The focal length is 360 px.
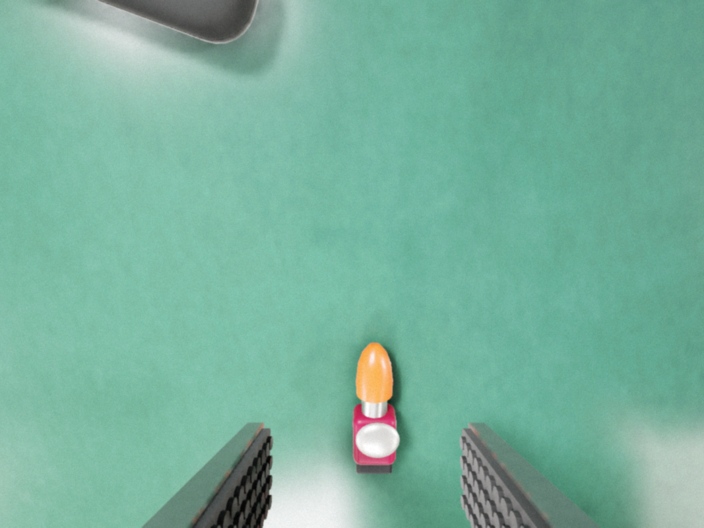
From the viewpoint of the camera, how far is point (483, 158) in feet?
0.41

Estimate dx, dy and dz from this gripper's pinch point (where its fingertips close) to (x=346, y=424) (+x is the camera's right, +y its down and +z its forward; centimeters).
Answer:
(-0.6, 1.1, 5.0)

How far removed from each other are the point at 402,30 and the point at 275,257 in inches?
3.43

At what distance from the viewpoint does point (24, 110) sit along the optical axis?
0.12m

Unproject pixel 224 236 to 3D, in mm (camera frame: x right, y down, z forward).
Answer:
(-46, -10, 132)

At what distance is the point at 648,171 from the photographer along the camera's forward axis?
12.5cm

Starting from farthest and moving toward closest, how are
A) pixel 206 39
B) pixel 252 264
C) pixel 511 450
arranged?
pixel 252 264 > pixel 206 39 > pixel 511 450

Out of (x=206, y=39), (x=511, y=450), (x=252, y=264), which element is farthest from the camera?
(x=252, y=264)

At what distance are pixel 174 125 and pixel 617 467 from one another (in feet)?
0.70

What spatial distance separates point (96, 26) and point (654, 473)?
26.5 cm

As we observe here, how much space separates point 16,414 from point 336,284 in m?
0.14

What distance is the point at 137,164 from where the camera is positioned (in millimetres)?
128

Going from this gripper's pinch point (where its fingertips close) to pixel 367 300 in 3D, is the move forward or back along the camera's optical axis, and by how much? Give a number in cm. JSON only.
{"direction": "forward", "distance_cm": 4.0}

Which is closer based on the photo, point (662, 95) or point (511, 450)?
point (511, 450)

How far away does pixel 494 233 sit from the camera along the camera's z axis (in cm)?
13.0

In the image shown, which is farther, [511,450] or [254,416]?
[254,416]

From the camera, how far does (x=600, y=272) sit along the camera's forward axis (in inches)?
5.19

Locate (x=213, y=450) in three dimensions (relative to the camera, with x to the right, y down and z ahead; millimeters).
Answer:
(-56, 76, 149)

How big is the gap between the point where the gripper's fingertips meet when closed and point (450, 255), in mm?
74

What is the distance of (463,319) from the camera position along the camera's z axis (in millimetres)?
136

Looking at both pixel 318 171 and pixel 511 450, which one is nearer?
pixel 511 450

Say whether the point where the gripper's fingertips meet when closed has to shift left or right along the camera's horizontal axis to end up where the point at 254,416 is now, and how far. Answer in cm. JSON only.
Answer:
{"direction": "left", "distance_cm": 4.3}

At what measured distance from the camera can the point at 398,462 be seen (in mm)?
149

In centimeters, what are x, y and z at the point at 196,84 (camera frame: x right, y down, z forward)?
(-5.2, -6.0, 12.3)

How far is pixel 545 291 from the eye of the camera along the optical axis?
13.4 centimetres

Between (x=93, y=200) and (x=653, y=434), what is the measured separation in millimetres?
231
